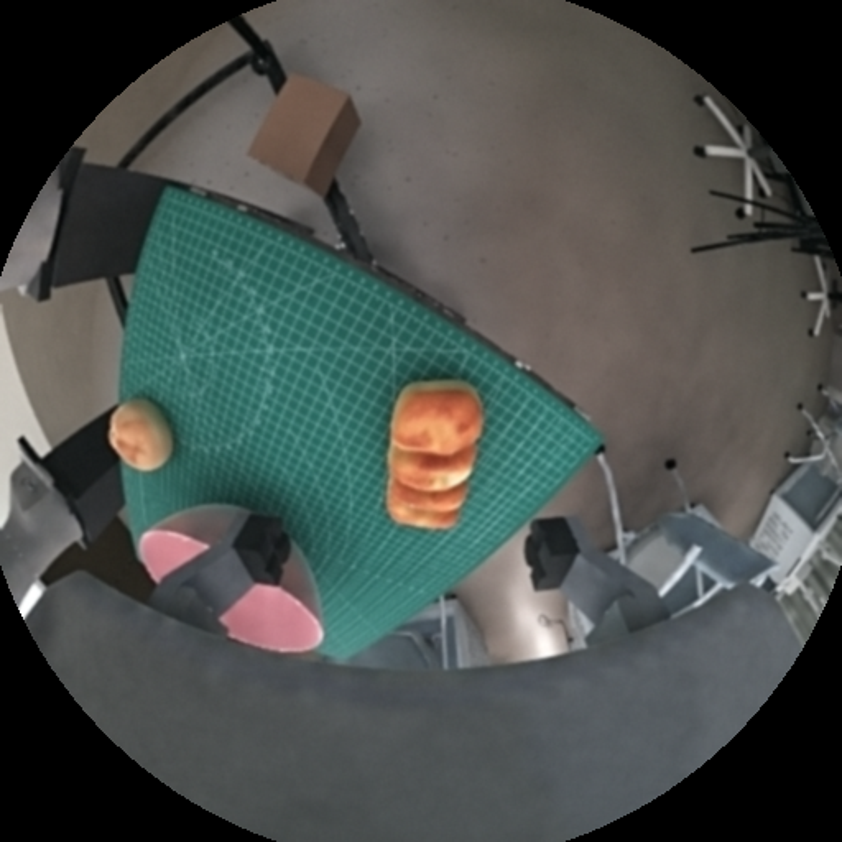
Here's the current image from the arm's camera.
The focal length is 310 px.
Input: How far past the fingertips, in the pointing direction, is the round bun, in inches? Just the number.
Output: 4
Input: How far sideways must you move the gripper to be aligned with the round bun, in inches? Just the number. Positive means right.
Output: -10
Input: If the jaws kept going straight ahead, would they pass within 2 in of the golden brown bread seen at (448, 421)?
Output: Yes
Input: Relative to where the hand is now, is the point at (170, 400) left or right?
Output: left
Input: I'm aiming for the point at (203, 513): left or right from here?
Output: left
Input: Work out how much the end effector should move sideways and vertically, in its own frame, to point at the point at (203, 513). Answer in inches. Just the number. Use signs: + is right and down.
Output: [-7, 4]
